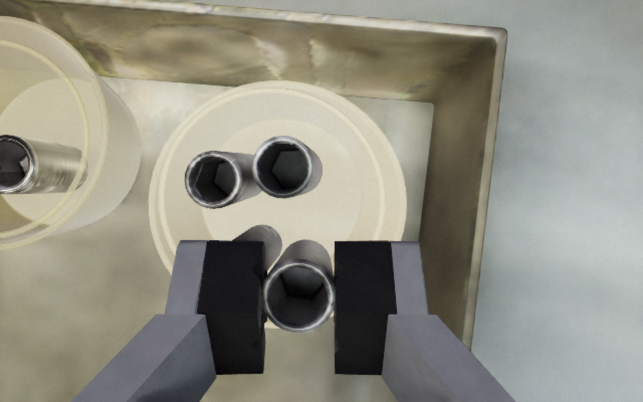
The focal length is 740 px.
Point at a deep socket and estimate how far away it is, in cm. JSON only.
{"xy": [291, 166], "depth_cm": 23.0}
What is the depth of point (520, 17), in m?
0.265
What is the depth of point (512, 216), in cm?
26.5
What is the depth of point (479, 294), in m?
0.265
